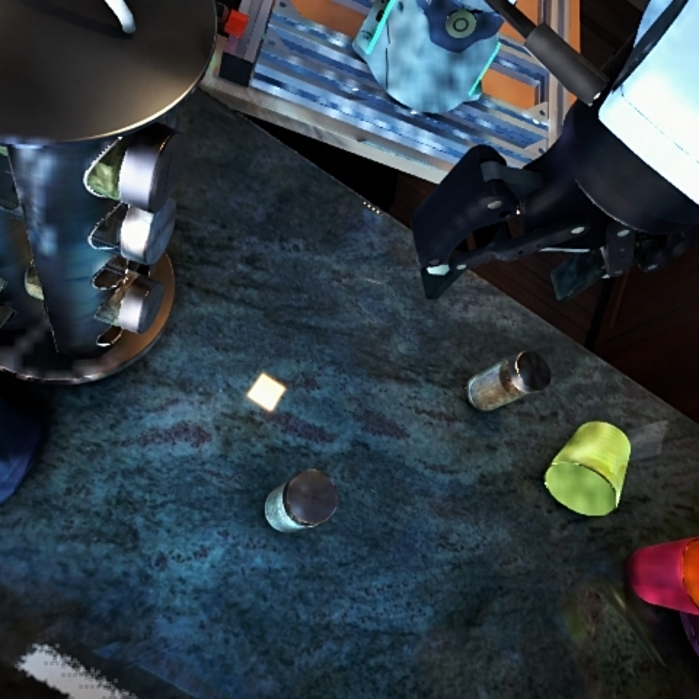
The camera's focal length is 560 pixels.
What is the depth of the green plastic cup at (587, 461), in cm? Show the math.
True size ≈ 10.6 cm
Endpoints: (575, 512), (598, 420)
Size in pixels = sqrt((598 - 575)^2 + (512 - 420)^2) = 95 px
Distance = focal length * true size / size in pixels = 560 * 10.6 / 95 = 62.5 cm
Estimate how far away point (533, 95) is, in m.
0.897
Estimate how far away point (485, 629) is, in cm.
56.4
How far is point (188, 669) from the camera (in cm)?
47.3
